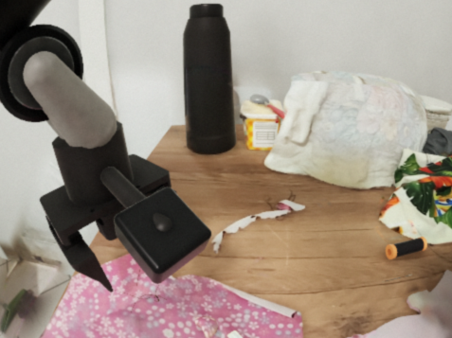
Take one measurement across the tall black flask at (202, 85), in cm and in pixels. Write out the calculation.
Real span ≈ 9.7 cm
Endpoints: (183, 87), (233, 84)
Span in the image = √((233 − 183)² + (87 − 84)²) = 50 px
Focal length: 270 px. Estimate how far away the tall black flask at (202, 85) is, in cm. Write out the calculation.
Depth = focal length × real span ÷ span in the image = 270 × 9.7 ÷ 50 = 52.4 cm
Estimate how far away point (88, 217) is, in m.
0.157
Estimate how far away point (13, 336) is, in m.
0.707
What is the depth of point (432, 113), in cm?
55.2
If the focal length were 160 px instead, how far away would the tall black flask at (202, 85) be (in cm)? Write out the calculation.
Depth = focal length × real span ÷ span in the image = 160 × 9.7 ÷ 50 = 31.0 cm
